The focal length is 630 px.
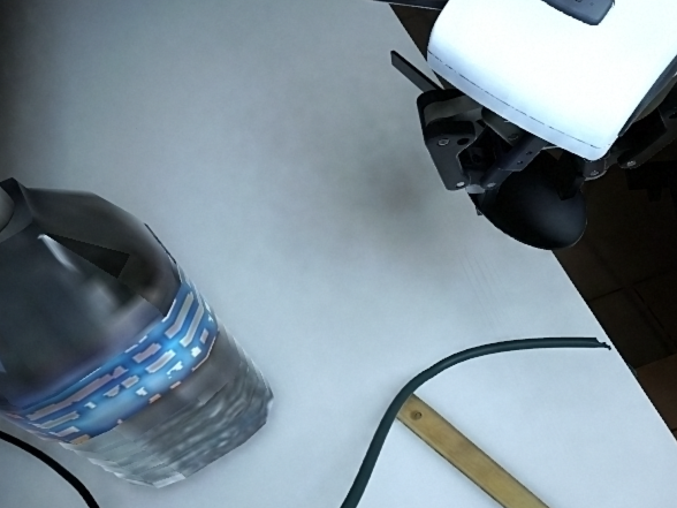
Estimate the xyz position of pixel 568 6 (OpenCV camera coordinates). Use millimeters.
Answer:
(65, -70, 179)

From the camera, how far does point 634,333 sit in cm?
156.1

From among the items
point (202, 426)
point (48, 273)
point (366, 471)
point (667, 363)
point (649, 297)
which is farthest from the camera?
point (649, 297)

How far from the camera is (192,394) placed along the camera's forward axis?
0.469m

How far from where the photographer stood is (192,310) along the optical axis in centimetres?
43.7

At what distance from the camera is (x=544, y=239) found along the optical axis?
0.358m

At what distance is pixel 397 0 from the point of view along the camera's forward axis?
9.63 inches

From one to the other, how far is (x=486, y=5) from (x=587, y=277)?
5.336 ft

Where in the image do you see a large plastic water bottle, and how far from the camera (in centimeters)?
[107, 328], 39.0 centimeters

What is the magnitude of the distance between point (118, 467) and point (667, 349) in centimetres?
140.5

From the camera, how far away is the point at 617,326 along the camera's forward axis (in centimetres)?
158.2

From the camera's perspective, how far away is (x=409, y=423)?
52.5cm

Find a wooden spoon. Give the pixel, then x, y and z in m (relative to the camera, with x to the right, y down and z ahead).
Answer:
(443, 439), at (0.085, 0.149, 0.510)

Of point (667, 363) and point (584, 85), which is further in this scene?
point (667, 363)

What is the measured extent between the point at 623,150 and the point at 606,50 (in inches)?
7.08

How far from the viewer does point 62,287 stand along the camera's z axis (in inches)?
14.79

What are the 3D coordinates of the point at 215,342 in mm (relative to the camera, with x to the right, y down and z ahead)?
(-91, 66, 471)

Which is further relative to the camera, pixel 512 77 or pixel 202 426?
pixel 202 426

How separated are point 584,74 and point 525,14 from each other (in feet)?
0.082
